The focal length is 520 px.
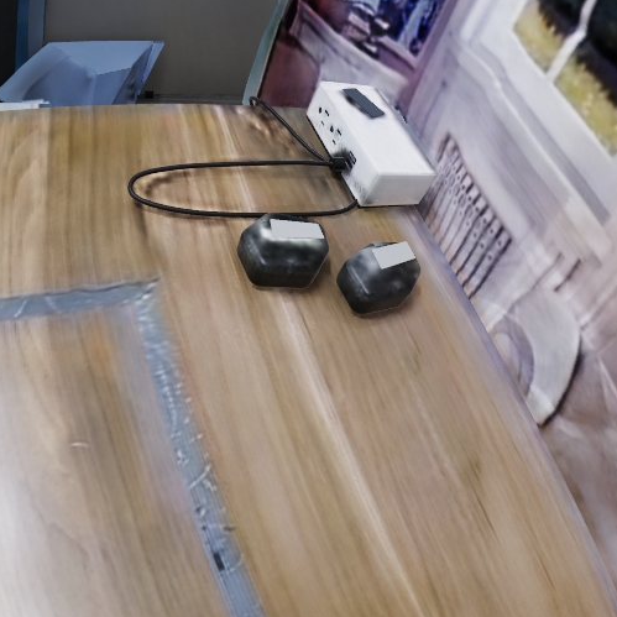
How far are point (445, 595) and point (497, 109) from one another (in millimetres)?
371

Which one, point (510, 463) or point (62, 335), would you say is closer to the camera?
point (62, 335)

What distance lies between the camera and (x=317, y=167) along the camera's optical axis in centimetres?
48.0

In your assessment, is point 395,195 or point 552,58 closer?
point 552,58

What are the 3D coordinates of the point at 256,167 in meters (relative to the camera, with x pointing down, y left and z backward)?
(-0.127, 0.048, -0.453)

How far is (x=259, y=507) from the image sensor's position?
29.1 cm

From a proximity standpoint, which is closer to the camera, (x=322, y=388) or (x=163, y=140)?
(x=322, y=388)

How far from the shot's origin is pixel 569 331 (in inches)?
13.58

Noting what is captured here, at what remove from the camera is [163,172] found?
415 millimetres

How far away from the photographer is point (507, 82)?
1.208 ft

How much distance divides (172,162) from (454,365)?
0.29 meters

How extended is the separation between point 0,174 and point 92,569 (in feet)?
1.00

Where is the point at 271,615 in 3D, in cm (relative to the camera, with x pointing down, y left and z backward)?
(17.3, 2.4, -25.6)

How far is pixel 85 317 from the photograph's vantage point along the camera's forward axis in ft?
1.06

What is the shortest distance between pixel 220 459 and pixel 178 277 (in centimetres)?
13.5

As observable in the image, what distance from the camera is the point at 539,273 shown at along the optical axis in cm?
36.4

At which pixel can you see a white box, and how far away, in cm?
[377,147], 44.8 cm

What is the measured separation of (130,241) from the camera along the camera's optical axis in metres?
0.37
